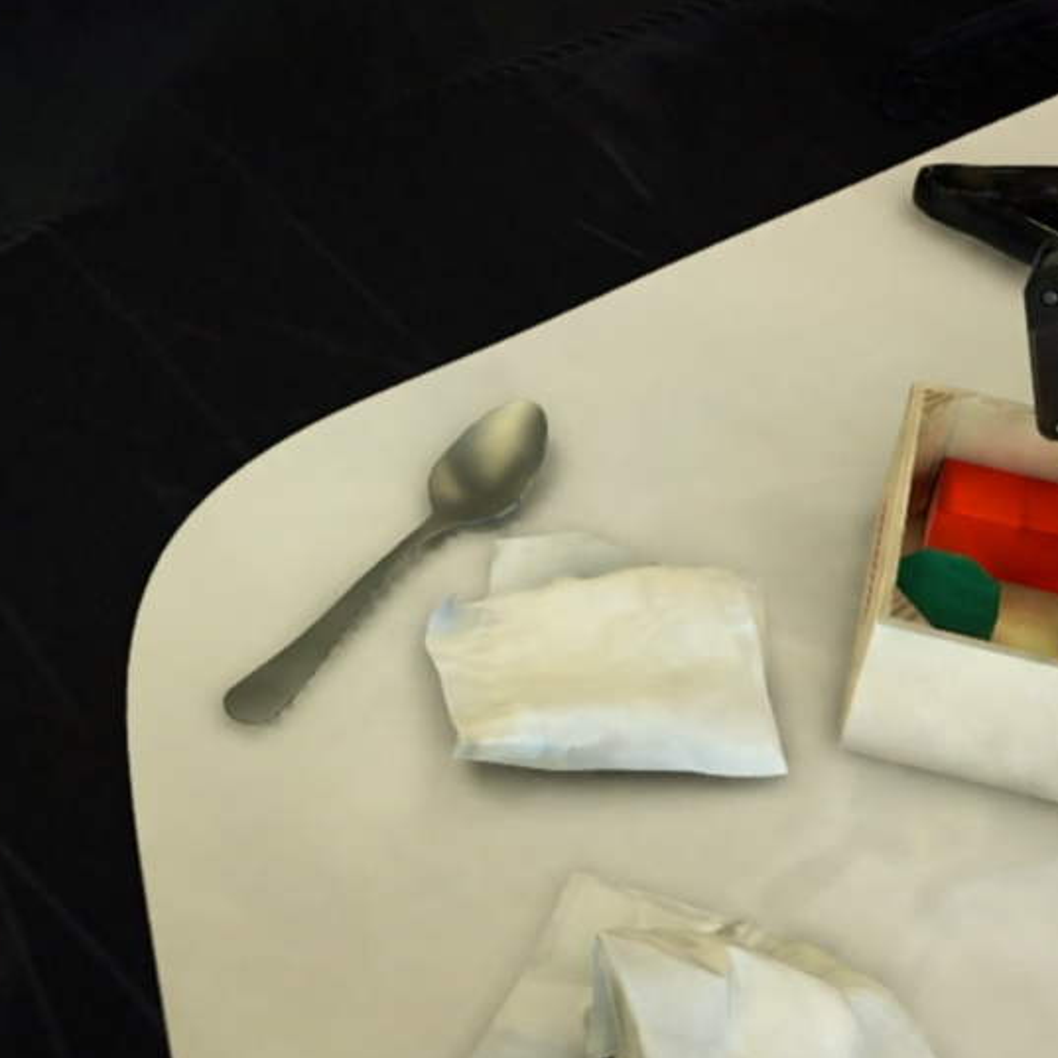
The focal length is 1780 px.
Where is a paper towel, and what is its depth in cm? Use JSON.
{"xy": [627, 666], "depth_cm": 60.2}
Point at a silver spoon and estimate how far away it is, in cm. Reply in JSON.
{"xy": [503, 477], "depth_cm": 68.5}
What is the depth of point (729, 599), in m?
0.62
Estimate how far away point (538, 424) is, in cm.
68.9
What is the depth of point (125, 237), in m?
2.04
